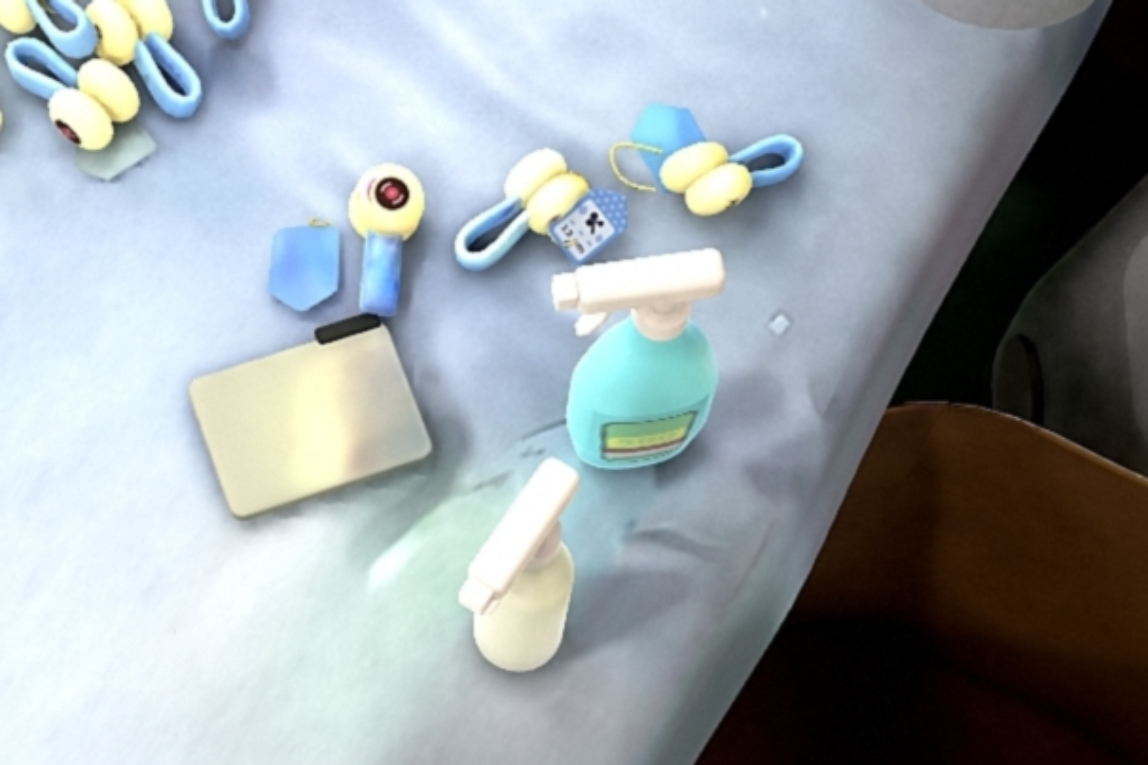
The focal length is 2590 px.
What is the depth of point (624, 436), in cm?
147.6
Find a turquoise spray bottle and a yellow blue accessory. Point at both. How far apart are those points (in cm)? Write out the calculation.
Turquoise spray bottle: pixel (639, 400), depth ≈ 143.1 cm
Yellow blue accessory: pixel (578, 205), depth ≈ 156.6 cm
Offset across the image ≈ 13.1 cm
Depth offset = 156.6 − 143.1 = 13.5 cm
Straight-line distance = √(offset across the image² + depth offset²) = √(13.1² + 13.5²) = 18.8 cm
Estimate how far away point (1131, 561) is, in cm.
186.9
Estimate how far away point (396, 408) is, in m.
1.537
